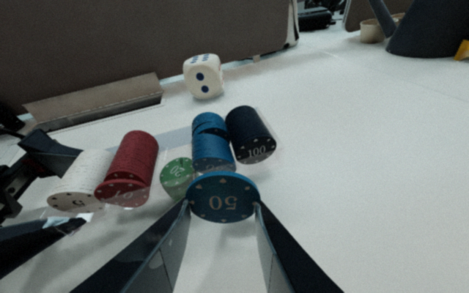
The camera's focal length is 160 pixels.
Does the white cube located at (206,71) lie on the left-hand or right-hand side of the gripper?
Answer:
left
For this image, determine the depth of the white cube located at (206,71). In cm, please. A rough figure will do.
Answer:
34
